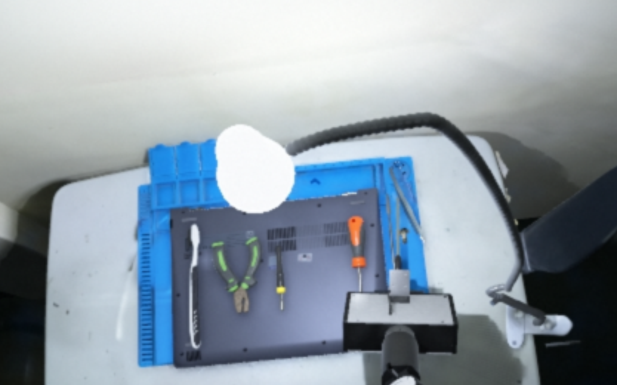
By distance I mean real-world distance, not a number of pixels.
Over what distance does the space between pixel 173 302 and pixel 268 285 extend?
0.508ft

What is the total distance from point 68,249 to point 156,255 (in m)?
0.15

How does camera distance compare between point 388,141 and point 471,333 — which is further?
point 388,141

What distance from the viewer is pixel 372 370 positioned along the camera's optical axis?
898 mm

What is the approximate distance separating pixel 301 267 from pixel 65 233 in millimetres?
414

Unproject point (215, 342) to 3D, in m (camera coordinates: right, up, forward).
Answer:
(-0.143, -0.233, 0.922)

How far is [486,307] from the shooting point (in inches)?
35.70

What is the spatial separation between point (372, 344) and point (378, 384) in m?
0.19

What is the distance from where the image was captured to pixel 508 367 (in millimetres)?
872

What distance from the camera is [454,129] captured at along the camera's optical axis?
0.39 m

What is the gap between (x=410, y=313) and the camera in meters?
0.74

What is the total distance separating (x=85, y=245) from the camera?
1.03 metres

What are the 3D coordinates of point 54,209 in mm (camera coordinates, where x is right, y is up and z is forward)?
(-436, -32, 1062)

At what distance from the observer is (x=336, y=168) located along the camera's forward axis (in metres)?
1.01

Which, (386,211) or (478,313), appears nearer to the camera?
(478,313)

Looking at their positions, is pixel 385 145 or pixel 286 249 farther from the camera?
pixel 385 145

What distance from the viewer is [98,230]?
3.404ft
